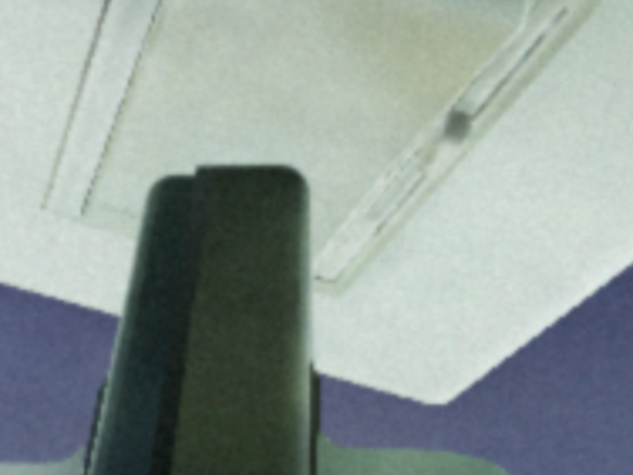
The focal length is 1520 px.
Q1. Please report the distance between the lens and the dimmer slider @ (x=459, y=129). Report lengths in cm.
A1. Somewhere near 12.6 centimeters.

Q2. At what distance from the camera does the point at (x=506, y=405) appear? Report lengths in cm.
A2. That's 20.4 centimeters.

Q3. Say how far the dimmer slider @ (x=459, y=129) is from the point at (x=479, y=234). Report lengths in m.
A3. It comes to 0.023 meters.

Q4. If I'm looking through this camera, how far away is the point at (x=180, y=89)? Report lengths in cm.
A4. It's roughly 13.0 centimeters from the lens.

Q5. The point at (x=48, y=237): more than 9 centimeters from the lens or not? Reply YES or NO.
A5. YES.

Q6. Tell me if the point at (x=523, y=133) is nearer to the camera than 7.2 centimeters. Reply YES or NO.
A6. NO.

